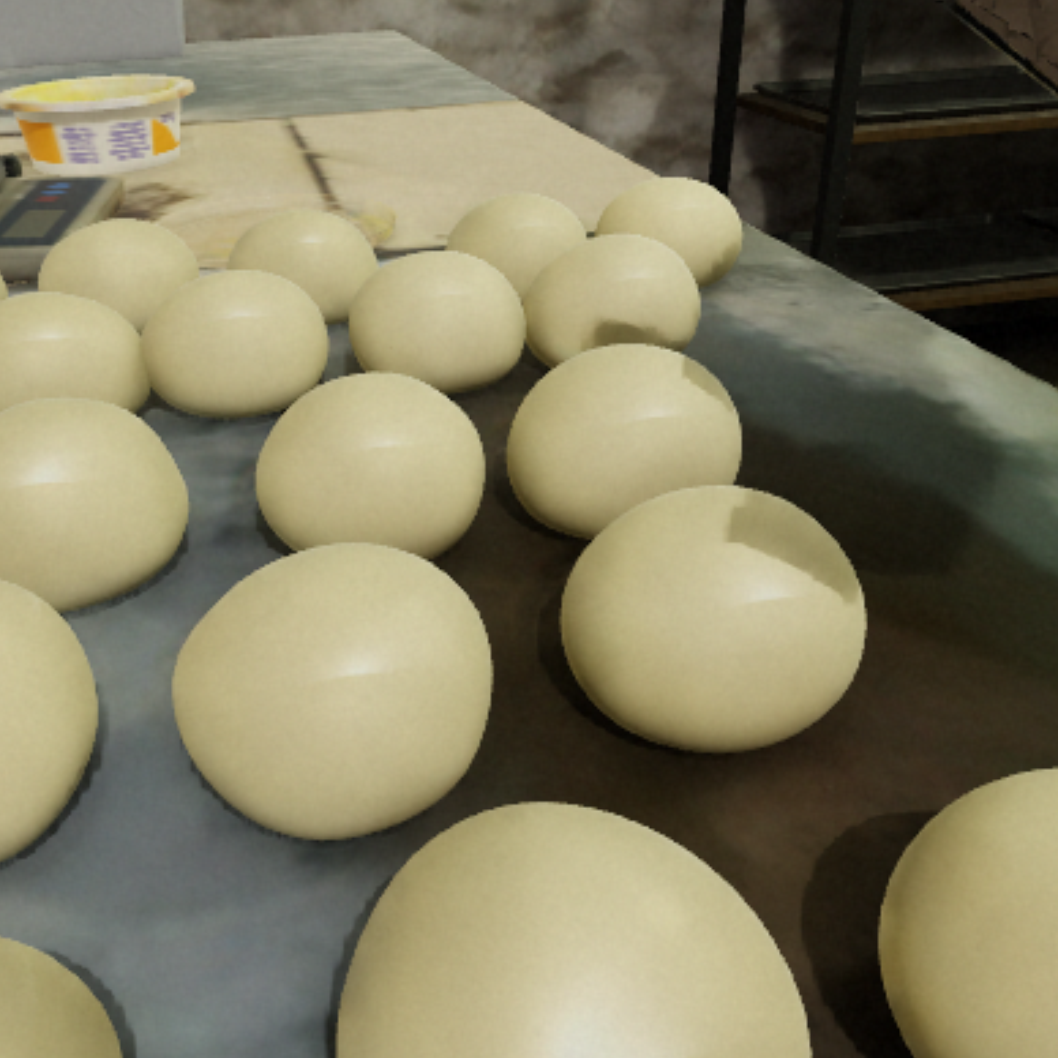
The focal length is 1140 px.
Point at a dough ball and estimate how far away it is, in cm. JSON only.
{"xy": [328, 737], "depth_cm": 18.3}
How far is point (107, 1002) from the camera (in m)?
0.171
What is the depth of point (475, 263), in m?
0.369
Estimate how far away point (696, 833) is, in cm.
19.7
